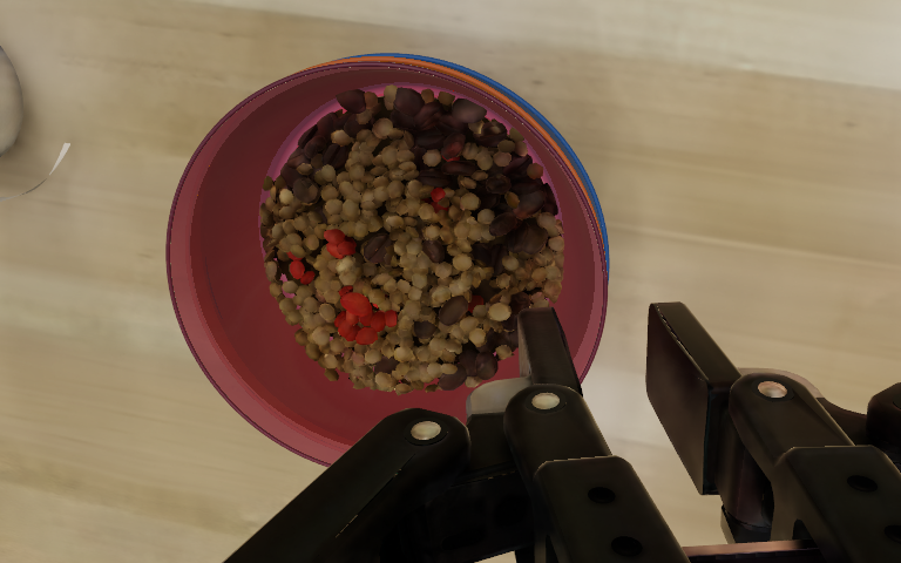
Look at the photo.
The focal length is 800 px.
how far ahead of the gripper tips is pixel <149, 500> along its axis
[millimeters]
137mm ahead.
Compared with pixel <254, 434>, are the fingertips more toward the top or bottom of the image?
The fingertips are closer to the top edge than pixel <254, 434>.
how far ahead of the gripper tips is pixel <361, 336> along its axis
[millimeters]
76mm ahead.
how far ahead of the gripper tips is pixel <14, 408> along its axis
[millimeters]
149mm ahead.
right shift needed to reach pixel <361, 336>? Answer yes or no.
No.
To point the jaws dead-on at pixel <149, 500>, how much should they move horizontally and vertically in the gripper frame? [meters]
The in-plane displacement from the gripper axis to pixel <149, 500> amounts to 0.153m left and 0.134m down.
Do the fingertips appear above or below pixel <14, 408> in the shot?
In the shot, the fingertips are above pixel <14, 408>.
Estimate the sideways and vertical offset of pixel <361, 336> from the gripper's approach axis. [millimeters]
It's 56mm left and 31mm down in the gripper's frame.
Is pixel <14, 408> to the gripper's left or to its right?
That's left.
